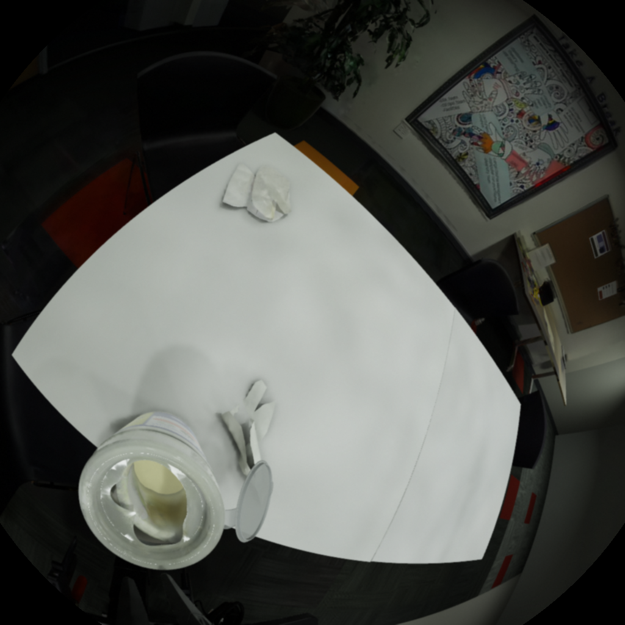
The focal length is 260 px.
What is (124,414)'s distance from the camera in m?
0.270

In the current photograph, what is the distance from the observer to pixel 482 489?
616 millimetres

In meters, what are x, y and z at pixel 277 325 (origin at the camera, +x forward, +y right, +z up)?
(0.431, -0.059, -0.021)

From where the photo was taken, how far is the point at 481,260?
93.2cm

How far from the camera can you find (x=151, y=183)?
62.3 centimetres

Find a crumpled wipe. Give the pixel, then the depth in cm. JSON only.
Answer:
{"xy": [268, 195], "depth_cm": 47.0}

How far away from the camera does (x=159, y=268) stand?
35.4 centimetres

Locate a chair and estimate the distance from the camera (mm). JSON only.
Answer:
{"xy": [218, 85], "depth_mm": 603}

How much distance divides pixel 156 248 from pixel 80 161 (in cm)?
138.9

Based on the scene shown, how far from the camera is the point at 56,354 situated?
23.6 cm

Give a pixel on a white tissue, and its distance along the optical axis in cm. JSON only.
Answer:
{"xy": [260, 420], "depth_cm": 36.1}

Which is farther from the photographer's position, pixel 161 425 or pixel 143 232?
pixel 143 232

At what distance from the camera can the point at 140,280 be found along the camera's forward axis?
1.094 feet

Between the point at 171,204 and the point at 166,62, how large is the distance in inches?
20.98

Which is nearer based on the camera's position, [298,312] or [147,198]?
[298,312]

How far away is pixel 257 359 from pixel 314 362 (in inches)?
4.00

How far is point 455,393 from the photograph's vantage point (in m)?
0.637

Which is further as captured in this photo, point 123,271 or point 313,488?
point 313,488

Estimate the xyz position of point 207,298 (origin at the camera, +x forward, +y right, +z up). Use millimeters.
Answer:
(382, -164, 22)

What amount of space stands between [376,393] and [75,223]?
4.681 feet
